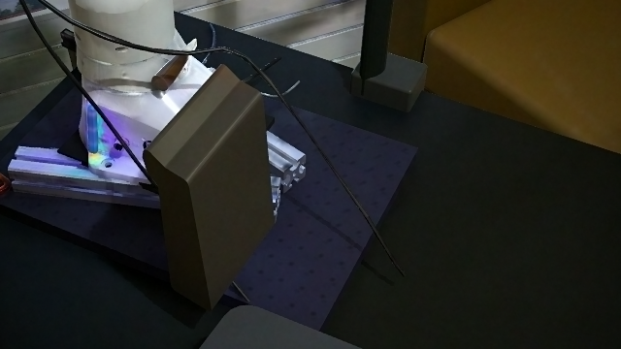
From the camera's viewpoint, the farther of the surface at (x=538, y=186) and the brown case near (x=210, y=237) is the surface at (x=538, y=186).
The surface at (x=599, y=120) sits 5 feet from the camera.
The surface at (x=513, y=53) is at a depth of 6 feet.
